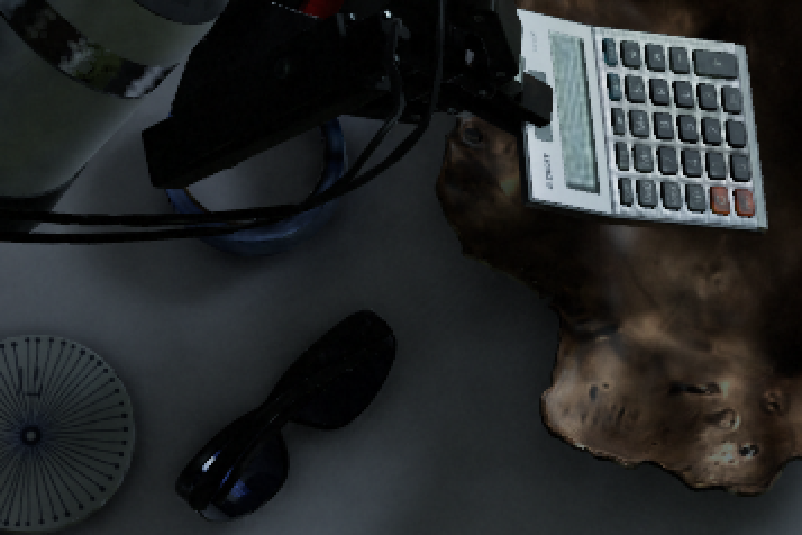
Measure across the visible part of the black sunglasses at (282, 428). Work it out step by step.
Actual size: about 13.2 cm
Endpoints: (195, 512), (390, 326)
Size in pixels = sqrt((390 - 195)^2 + (512 - 326)^2) = 269 px
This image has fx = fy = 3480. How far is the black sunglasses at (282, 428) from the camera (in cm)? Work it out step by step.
Depth = focal length * actual size / size in pixels = 3480 * 13.2 / 269 = 170.8 cm
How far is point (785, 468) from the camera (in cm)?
175.4
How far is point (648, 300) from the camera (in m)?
1.758
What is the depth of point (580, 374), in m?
1.725
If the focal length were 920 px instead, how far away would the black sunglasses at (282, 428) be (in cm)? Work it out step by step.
Depth = focal length * actual size / size in pixels = 920 * 13.2 / 269 = 45.1 cm
